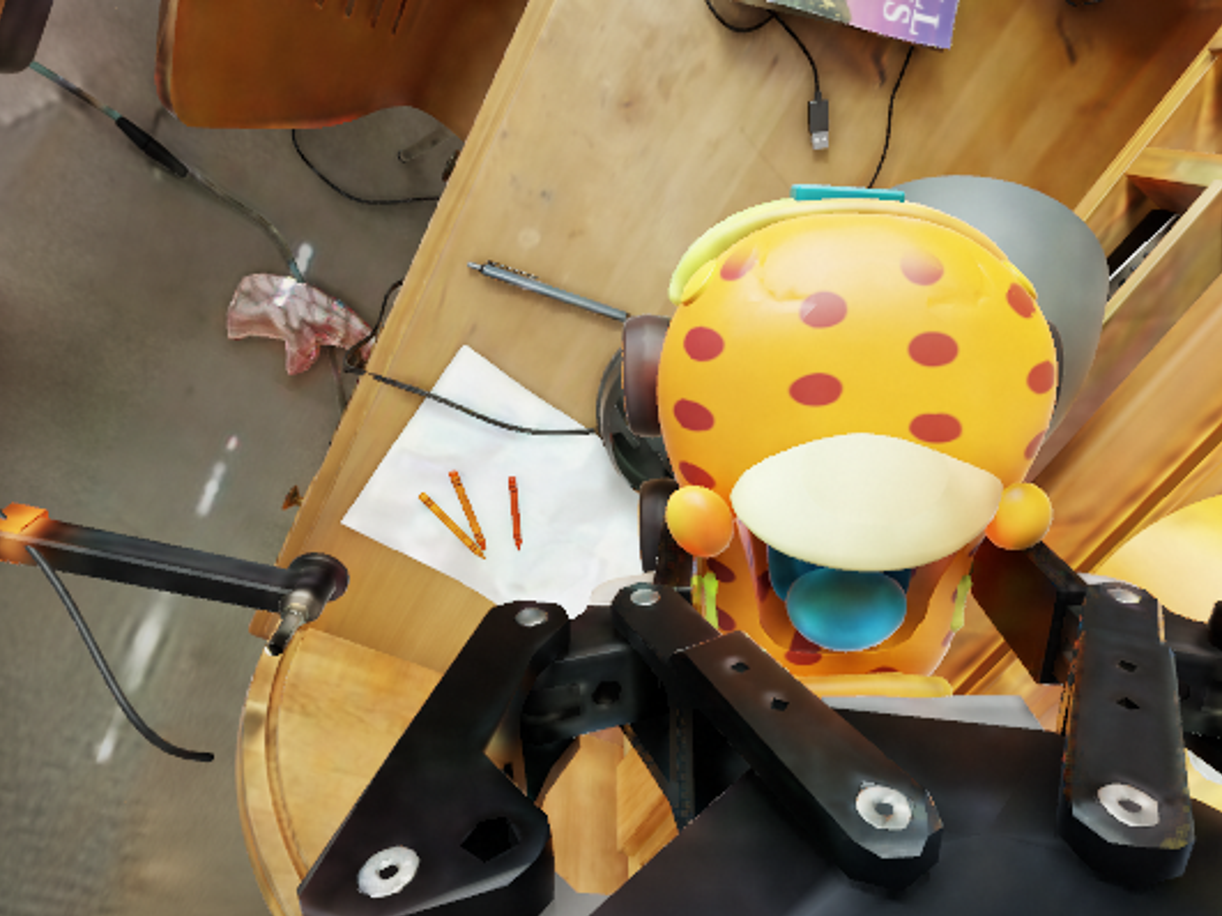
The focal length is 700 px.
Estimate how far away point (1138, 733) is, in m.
0.082
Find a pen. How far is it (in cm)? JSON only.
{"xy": [505, 277], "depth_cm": 56.9}
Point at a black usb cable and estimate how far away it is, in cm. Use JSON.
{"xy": [818, 130], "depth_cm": 54.6}
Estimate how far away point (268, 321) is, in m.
1.223
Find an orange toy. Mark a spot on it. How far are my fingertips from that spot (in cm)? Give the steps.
Where the fingertips would meet: at (831, 540), depth ~ 17.2 cm
Orange toy: at (873, 350), depth ~ 12.5 cm
Forward = object depth - fingertip depth = 12.5 - 17.2 = -4.7 cm
Right of the fingertips ~ 0.0 cm
Down from the fingertips ~ -3.7 cm
Total distance = sqrt(forward**2 + right**2 + down**2) = sqrt((-4.7)**2 + 0.0**2 + (-3.7)**2) = 6.0 cm
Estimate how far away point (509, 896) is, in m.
0.069
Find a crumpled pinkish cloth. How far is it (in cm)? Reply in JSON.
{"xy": [298, 307], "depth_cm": 121.6}
